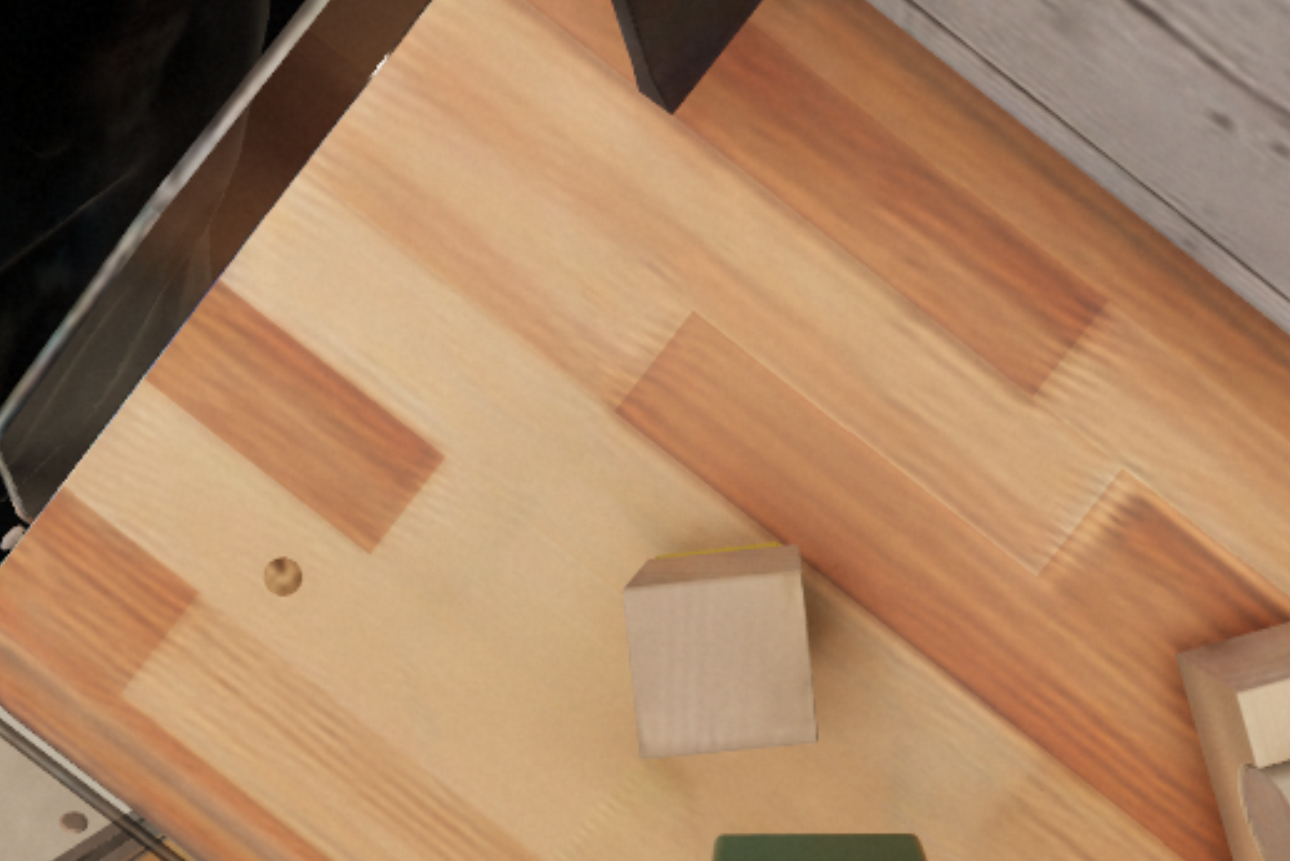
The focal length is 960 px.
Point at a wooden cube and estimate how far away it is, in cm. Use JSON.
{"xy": [694, 685], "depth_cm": 15.8}
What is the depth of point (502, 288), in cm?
21.7
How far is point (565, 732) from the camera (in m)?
0.218
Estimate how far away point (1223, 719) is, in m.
0.197
